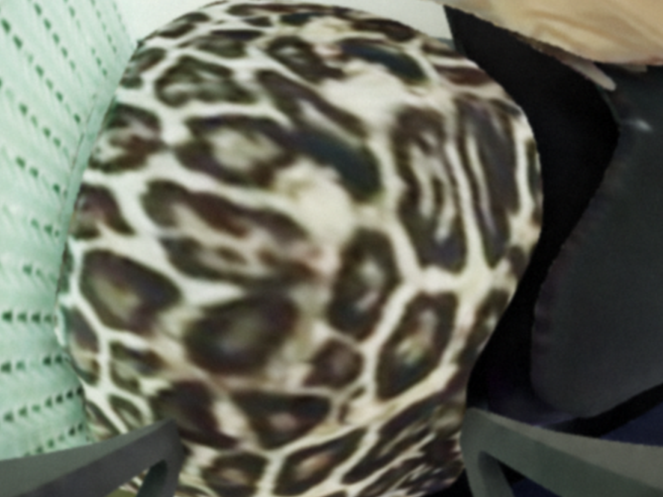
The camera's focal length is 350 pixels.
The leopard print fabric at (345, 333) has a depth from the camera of 8.4 centimeters.
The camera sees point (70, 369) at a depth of 11.3 centimeters.
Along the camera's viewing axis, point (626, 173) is 7.7 centimeters out.
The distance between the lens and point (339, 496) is 10.2 centimeters.
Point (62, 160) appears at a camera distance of 10.9 centimeters.
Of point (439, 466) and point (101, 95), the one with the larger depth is point (101, 95).
